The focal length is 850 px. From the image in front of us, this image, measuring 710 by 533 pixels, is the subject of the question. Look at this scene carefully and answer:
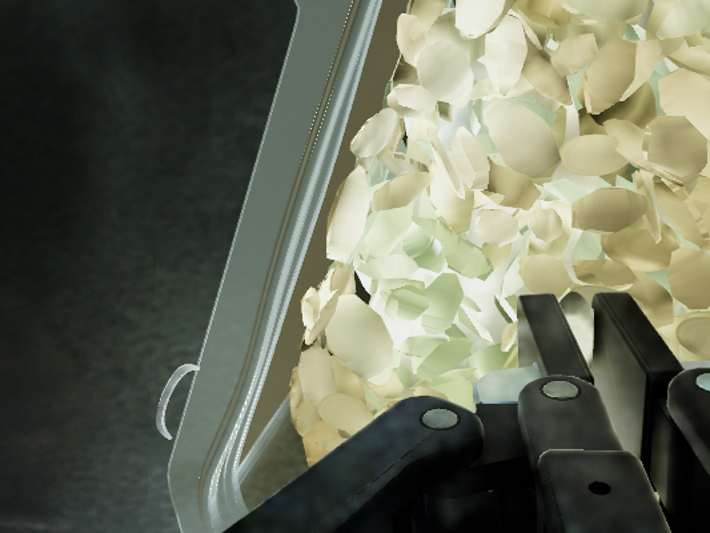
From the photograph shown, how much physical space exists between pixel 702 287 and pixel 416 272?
6.5 centimetres

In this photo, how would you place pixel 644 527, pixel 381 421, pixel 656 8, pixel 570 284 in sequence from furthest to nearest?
1. pixel 570 284
2. pixel 656 8
3. pixel 381 421
4. pixel 644 527

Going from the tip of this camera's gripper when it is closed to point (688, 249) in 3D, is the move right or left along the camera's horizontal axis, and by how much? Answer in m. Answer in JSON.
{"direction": "right", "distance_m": 0.028}

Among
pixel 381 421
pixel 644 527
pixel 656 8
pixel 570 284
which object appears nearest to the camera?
pixel 644 527

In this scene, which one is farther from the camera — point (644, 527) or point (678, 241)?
point (678, 241)

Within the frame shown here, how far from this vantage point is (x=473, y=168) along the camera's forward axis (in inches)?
7.27

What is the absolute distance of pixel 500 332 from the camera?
21.9 centimetres

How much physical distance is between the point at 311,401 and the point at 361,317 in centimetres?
2.8

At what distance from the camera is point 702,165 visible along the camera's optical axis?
17.5 cm

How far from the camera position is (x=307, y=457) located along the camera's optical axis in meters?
0.225

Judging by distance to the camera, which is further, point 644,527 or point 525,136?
point 525,136

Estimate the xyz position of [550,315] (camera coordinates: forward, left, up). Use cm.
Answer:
(15.5, -3.6, -0.9)

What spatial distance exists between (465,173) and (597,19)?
0.140ft

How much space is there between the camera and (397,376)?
0.684 ft

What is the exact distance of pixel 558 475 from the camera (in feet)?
0.316

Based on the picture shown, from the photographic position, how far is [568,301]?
0.537ft

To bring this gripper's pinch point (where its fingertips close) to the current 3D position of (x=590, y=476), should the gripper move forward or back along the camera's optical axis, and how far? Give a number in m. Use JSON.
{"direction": "back", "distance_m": 0.073}

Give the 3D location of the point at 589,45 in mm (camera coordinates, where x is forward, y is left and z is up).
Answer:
(174, -48, 45)

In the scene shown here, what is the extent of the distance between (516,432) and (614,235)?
3.08 inches

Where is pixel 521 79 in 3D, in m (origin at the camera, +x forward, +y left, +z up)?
(0.185, -0.036, 0.041)

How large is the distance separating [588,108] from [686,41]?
2.3 cm

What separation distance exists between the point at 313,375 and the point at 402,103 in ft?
0.243

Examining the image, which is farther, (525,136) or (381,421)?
(525,136)

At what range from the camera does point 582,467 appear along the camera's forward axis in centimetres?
9.7

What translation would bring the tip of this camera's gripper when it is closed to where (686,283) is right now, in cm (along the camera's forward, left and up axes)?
(1.5, -2.9, 1.0)

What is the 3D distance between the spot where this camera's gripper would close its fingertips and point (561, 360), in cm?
3.2

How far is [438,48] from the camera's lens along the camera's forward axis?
0.581ft
